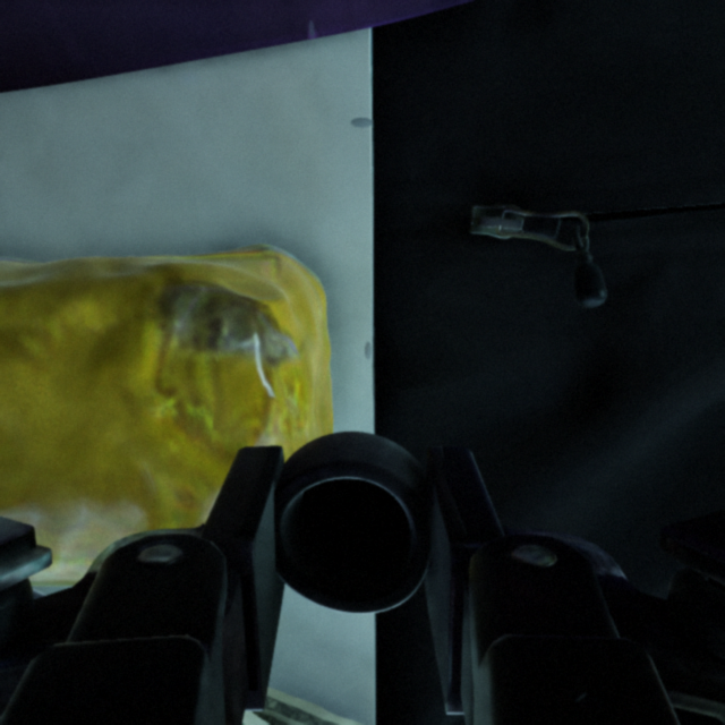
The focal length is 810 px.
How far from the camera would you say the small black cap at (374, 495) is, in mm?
about 126 mm
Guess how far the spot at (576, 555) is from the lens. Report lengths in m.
about 0.081 m
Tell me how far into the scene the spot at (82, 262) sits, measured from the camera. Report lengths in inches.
about 6.6 in
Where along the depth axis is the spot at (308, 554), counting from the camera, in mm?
about 120 mm
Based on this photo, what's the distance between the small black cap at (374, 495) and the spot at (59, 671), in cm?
about 7.6 cm
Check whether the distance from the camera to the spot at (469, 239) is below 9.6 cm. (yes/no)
no
